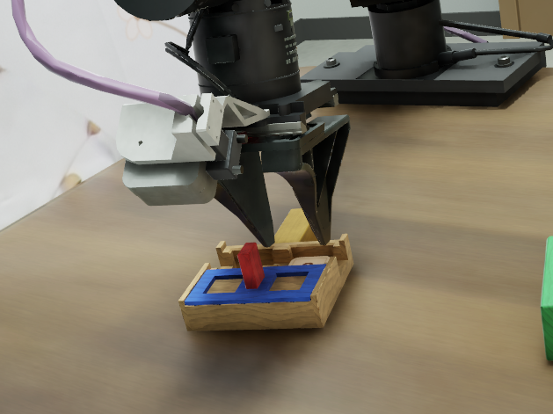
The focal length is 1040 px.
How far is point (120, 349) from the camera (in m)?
0.655
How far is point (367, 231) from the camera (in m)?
0.722
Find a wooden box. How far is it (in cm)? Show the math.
Location: (267, 287)
Edges: (199, 271), (352, 267)
Span in pixels = √((352 − 199)² + (271 − 267)²) = 153 px
Actual span ≈ 9.8 cm
Distance = focal length × actual span ÷ span in pixels = 1040 × 9.8 ÷ 153 = 66.6 cm
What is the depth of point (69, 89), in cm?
92.1
